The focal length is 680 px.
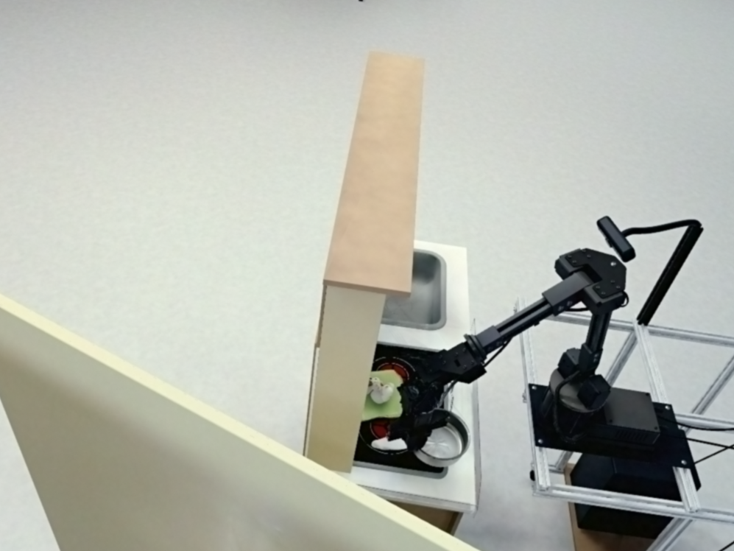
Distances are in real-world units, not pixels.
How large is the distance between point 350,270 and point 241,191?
6.632 feet

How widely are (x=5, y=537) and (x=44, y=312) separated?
750 millimetres

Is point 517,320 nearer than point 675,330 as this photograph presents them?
Yes

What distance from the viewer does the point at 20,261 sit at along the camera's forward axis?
7.577 ft

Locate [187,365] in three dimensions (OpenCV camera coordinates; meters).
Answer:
(-0.548, 0.275, 2.074)

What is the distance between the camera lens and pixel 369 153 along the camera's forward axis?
3.331ft

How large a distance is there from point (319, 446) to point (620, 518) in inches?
39.27

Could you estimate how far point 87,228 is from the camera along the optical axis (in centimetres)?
247.3

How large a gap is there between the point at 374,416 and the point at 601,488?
751mm

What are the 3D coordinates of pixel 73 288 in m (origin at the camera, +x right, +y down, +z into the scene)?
(-0.969, 0.043, 2.250)

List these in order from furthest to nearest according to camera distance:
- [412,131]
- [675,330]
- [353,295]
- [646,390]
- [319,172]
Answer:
[319,172]
[646,390]
[675,330]
[412,131]
[353,295]

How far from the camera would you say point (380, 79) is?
1.20 meters

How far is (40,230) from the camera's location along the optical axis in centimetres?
243.4

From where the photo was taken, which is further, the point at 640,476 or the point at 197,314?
the point at 197,314

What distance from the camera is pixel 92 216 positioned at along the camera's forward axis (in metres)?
2.52

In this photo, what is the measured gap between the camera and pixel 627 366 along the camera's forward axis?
90.52 inches

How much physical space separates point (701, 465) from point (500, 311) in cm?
78.6

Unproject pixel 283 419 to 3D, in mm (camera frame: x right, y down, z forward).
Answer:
(-244, 418, 1974)

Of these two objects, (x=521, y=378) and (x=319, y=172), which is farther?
(x=319, y=172)

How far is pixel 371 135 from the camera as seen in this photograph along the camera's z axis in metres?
1.05

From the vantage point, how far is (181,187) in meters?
2.72

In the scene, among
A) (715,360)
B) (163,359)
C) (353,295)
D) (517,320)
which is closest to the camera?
(353,295)

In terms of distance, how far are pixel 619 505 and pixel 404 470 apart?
1.261 ft
